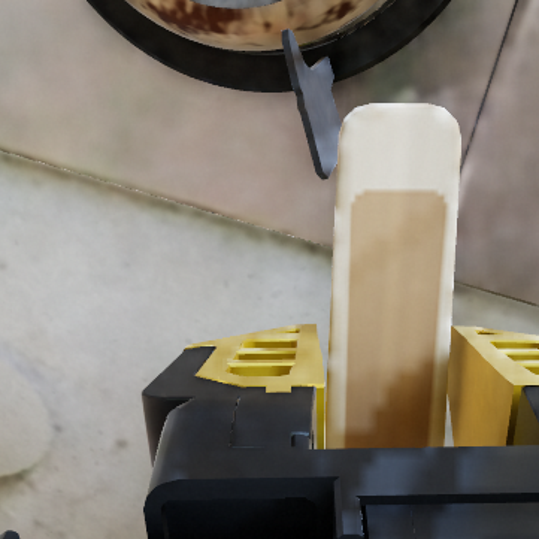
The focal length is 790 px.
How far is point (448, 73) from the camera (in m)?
0.317
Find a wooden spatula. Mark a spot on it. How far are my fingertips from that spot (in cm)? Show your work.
Where the fingertips would meet: at (381, 355), depth ≈ 18.0 cm
Wooden spatula: at (374, 235), depth ≈ 15.1 cm
Forward = object depth - fingertip depth = 15.1 - 18.0 = -2.9 cm
Right of the fingertips ≈ -0.4 cm
Down from the fingertips ≈ -2.5 cm
Distance = sqrt(forward^2 + right^2 + down^2) = sqrt((-2.9)^2 + (-0.4)^2 + (-2.5)^2) = 3.8 cm
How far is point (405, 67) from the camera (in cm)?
31.9
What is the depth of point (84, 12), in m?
0.336
